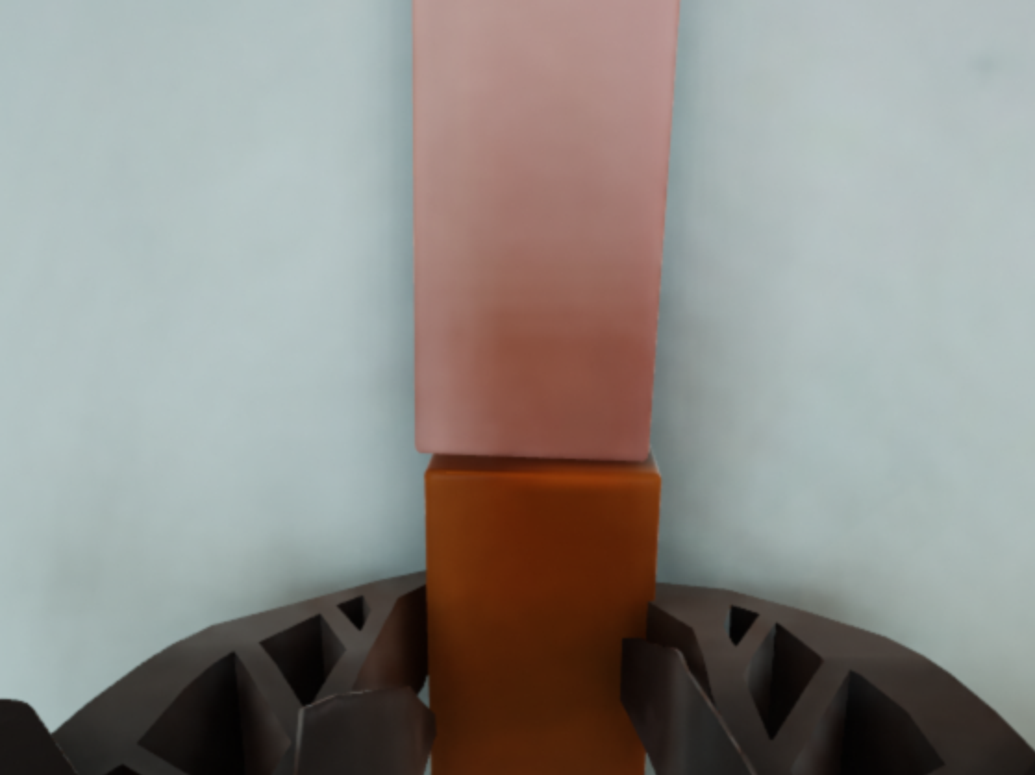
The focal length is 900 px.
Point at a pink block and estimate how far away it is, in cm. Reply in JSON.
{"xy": [519, 84], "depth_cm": 9.3}
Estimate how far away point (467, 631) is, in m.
0.109
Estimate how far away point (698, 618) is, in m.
0.100
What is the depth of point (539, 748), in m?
0.114
